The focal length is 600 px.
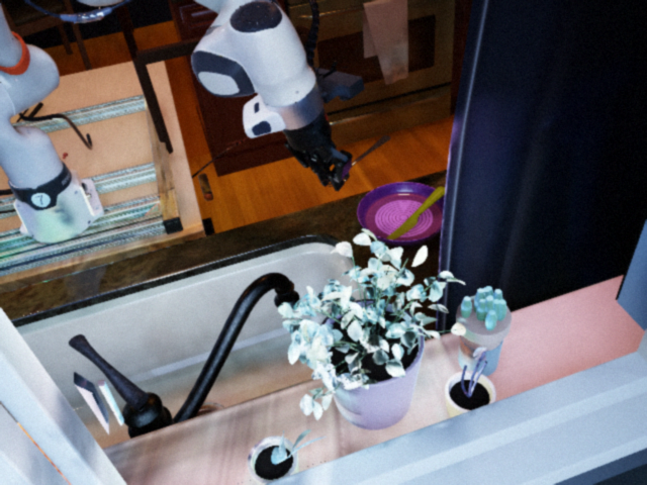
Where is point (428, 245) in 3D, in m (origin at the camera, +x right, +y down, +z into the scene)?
(0.200, 0.005, 1.137)

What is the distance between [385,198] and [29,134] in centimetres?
73.2

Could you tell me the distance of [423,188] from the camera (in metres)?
1.24

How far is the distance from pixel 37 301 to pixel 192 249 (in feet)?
1.00

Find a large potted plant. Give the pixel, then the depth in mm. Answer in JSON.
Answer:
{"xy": [364, 376], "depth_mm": 485}

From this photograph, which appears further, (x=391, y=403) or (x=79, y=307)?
(x=79, y=307)

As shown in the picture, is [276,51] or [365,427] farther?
[276,51]

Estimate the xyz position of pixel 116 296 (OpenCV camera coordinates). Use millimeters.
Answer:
(-397, 104, 1142)

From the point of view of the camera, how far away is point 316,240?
1.20 m

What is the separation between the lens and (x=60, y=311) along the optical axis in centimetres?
112.3

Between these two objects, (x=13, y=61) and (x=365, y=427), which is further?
(x=13, y=61)

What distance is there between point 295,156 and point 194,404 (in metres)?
0.49

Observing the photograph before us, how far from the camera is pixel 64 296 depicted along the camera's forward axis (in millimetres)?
1134

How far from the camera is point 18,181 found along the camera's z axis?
122.8 centimetres

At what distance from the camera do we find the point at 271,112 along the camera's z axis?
894 millimetres

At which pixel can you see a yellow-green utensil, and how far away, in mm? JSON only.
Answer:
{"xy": [405, 227], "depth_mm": 1161}

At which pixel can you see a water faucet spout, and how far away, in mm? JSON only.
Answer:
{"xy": [197, 397], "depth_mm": 720}

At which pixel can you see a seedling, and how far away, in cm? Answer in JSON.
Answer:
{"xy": [458, 386], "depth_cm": 56.2}

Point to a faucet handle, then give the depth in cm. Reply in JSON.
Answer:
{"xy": [85, 348], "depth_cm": 65.0}

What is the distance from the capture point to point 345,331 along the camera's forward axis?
546mm

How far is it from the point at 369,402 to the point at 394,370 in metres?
0.06

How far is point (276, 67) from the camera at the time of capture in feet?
2.70
